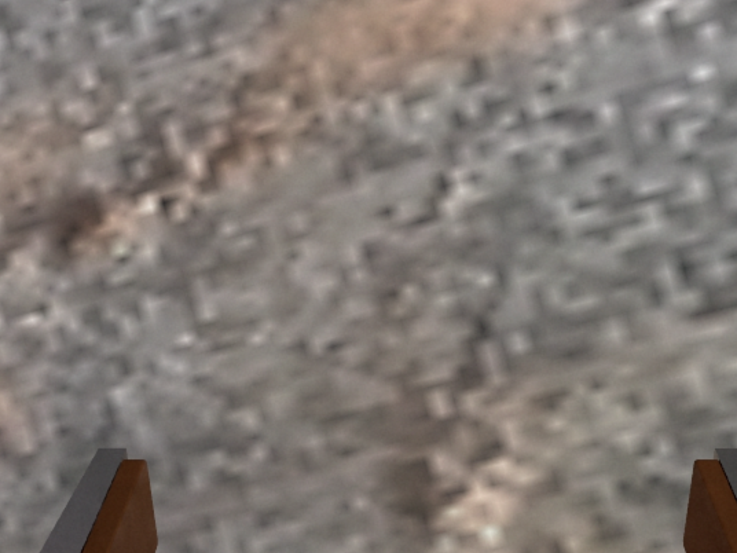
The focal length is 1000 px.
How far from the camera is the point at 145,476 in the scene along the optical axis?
137 mm

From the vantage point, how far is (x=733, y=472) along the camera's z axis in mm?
130

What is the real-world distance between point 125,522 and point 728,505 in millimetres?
76

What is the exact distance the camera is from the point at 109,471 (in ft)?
0.441

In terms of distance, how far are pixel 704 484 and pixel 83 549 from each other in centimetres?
7.8

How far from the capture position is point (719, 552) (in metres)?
0.123

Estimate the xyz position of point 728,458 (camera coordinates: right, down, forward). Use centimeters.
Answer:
(4.8, 2.4, 13.2)

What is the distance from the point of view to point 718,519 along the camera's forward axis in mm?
123

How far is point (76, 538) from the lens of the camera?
0.403 ft

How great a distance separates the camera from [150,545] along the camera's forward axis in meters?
0.140

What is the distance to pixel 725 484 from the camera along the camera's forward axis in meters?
0.128

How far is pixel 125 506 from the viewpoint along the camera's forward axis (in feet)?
0.422

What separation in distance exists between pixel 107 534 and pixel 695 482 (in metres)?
0.076

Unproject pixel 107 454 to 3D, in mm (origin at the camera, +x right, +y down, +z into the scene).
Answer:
(-35, 24, 138)

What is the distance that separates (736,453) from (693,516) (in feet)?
0.034

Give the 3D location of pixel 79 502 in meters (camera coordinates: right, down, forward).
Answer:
(-0.036, 0.028, 0.129)
